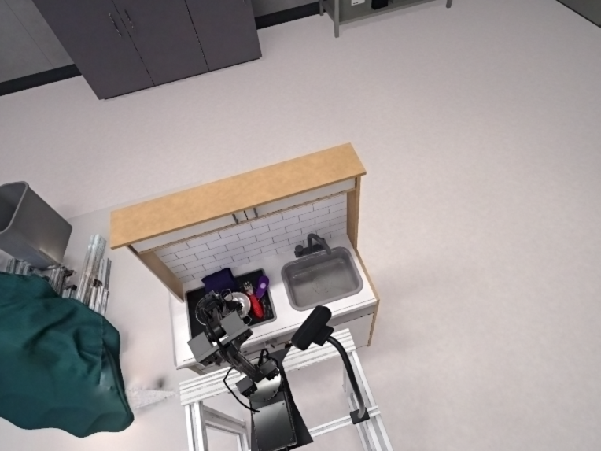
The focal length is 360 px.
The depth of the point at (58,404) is 1441 mm.
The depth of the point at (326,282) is 1223 mm.
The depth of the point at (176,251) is 1069 mm.
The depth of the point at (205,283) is 1191 mm.
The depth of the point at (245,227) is 1068 mm.
